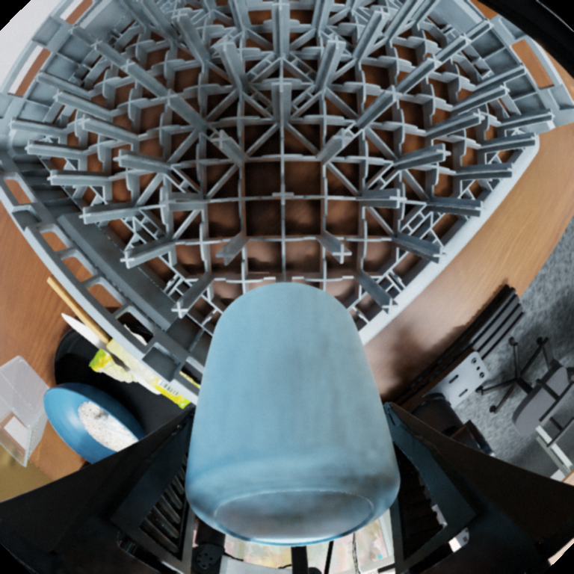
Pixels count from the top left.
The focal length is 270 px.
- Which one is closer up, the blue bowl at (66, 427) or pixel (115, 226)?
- Pixel (115, 226).
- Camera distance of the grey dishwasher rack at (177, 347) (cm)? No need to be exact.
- About 22 cm.
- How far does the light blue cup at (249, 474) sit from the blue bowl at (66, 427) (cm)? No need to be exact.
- About 51 cm.
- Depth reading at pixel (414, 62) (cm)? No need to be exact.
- About 19 cm.
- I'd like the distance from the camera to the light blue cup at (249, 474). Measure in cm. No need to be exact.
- About 4 cm.
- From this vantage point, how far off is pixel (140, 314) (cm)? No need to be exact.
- About 21 cm.
